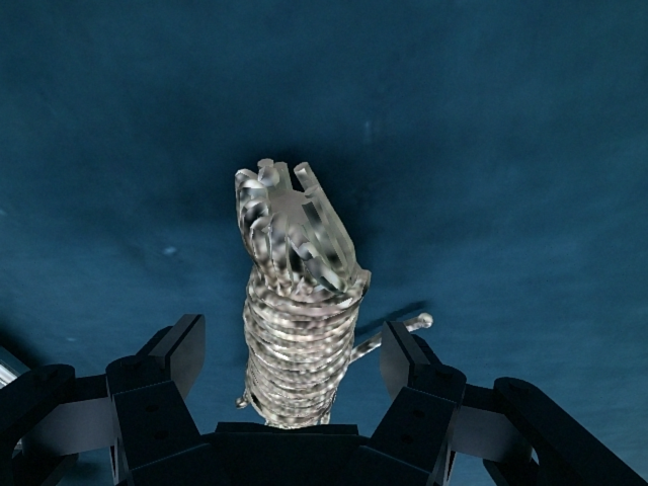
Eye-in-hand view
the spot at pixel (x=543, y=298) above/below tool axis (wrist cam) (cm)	up 0.7
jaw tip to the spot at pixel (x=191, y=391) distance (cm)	13.2
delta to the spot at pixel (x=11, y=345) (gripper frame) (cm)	left 15.7, down 2.7, forward 6.0
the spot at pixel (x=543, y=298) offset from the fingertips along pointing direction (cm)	2.6
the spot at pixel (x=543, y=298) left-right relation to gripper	right
